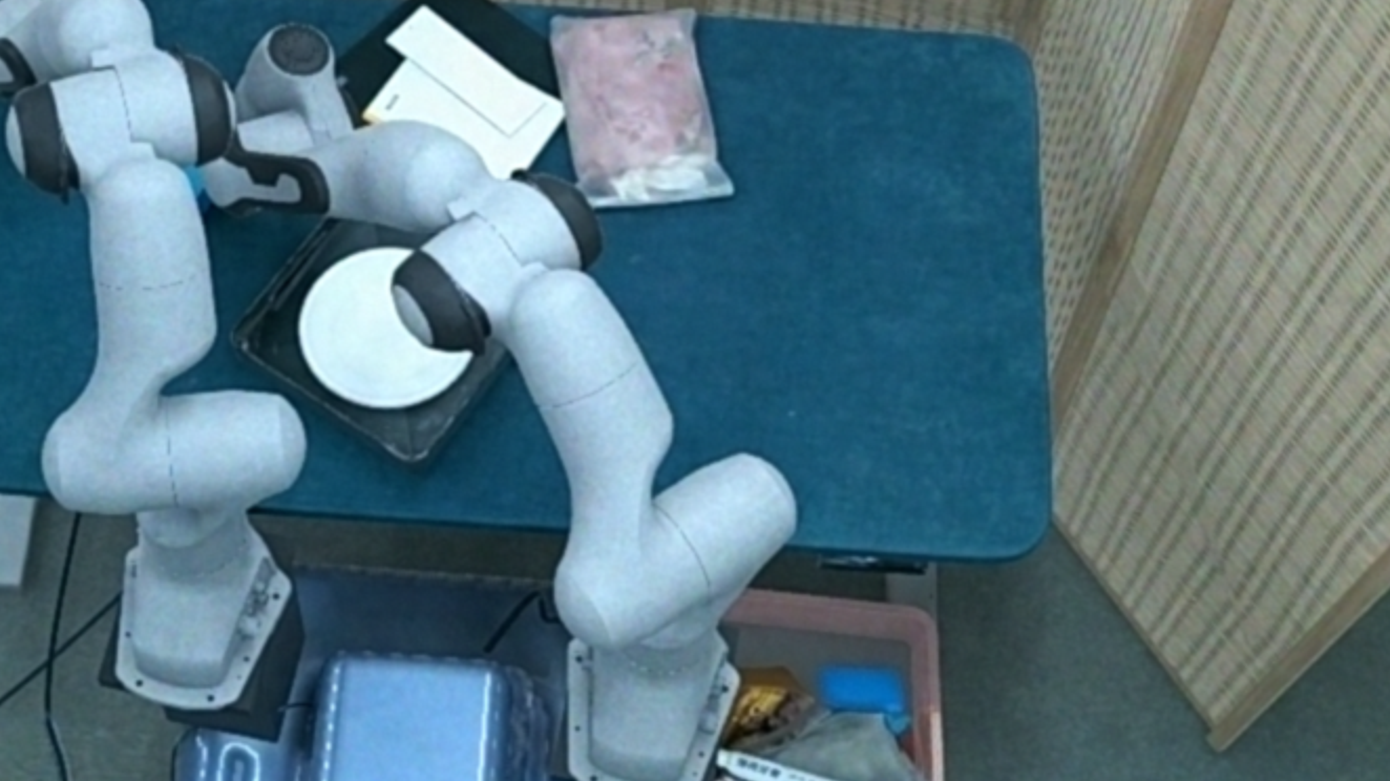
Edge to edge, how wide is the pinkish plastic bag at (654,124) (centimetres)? ~18 cm
